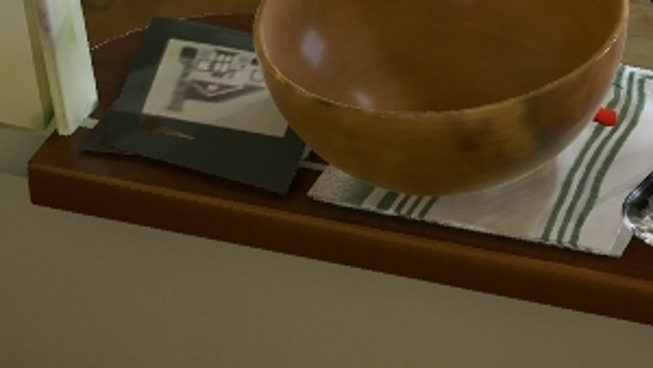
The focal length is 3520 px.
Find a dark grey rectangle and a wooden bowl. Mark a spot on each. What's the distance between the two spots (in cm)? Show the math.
Dark grey rectangle: pixel (173, 92), depth ≈ 275.5 cm
Wooden bowl: pixel (449, 86), depth ≈ 272.9 cm
Offset in the image plane ≈ 21.7 cm
Depth offset = 275.5 - 272.9 = 2.6 cm
Total distance = √(offset in the image plane² + depth offset²) = √(21.7² + 2.6²) = 21.9 cm
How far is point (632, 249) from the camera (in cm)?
257.9
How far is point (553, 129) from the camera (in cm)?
254.5
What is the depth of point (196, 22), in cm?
281.7
